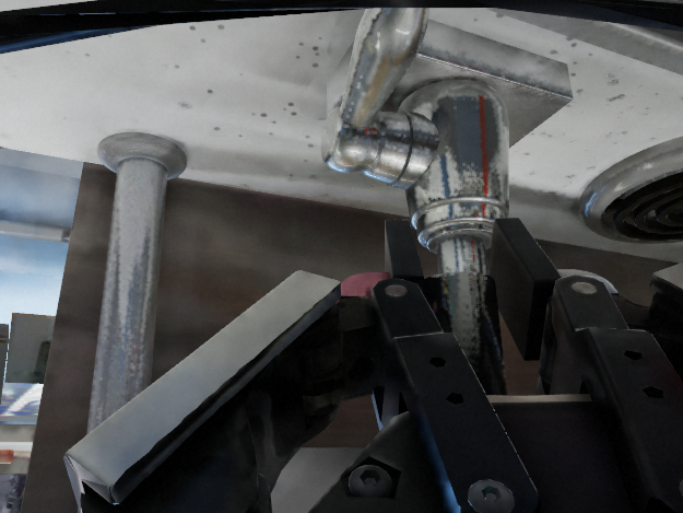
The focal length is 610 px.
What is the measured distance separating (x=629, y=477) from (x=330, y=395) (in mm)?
60

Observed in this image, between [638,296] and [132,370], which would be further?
[638,296]

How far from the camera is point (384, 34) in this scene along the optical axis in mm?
190

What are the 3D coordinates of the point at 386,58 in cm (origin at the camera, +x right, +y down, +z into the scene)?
(1.4, -6.3, 19.5)

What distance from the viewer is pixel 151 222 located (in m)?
0.295

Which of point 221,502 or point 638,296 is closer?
point 221,502

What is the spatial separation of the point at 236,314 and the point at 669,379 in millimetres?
262

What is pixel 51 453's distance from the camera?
27.3 cm

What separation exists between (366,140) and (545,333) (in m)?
0.113

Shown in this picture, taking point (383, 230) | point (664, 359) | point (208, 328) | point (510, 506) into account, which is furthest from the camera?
point (383, 230)

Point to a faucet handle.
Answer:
(377, 151)

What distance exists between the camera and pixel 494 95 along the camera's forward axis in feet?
0.772

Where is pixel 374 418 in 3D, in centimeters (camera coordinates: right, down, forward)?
(1.8, 9.1, 34.2)

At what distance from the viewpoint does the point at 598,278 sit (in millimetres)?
138

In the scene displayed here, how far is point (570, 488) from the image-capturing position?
81 millimetres

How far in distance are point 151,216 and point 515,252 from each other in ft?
0.662

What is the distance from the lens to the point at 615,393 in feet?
0.287

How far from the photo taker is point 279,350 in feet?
0.340
